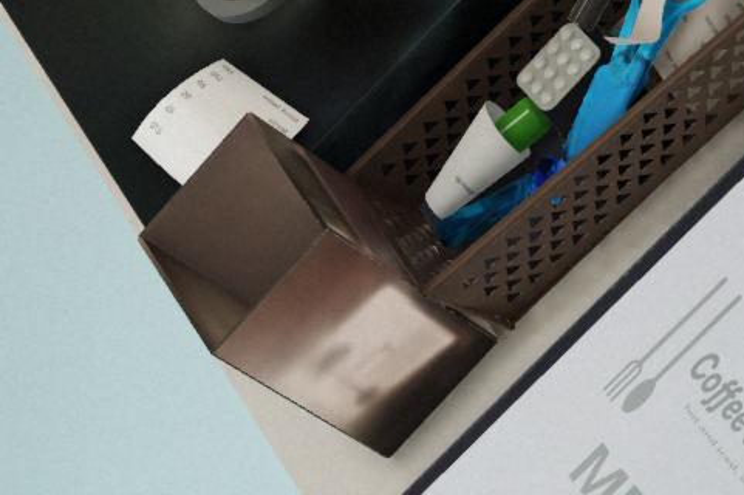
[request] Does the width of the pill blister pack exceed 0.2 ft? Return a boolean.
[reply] False
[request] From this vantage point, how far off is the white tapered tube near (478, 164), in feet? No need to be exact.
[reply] Approximately 7 ft.
